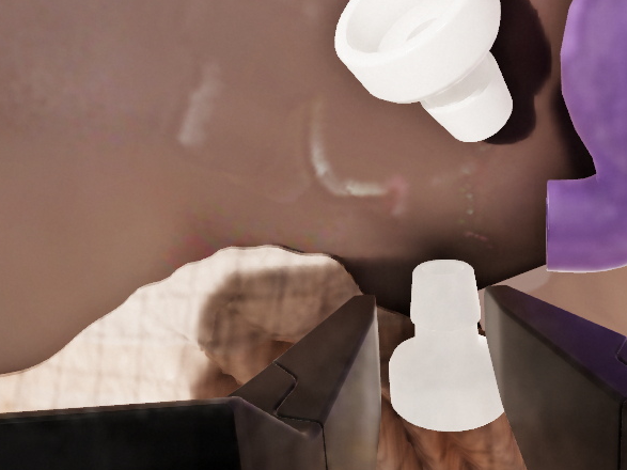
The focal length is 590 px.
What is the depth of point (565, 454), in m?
0.074
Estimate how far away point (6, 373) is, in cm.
12.4
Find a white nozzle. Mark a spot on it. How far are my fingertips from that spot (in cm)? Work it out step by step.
Where the fingertips would meet: at (431, 318), depth: about 11.1 cm
White nozzle: at (427, 364), depth: about 11.4 cm
Forward = object depth - fingertip depth = 11.4 - 11.1 = 0.3 cm
Right of the fingertips: about 0.0 cm
Down from the fingertips: about 1.0 cm
Total distance = sqrt(forward^2 + right^2 + down^2) = sqrt(0.3^2 + 0.0^2 + 1.0^2) = 1.0 cm
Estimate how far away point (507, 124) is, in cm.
11.3
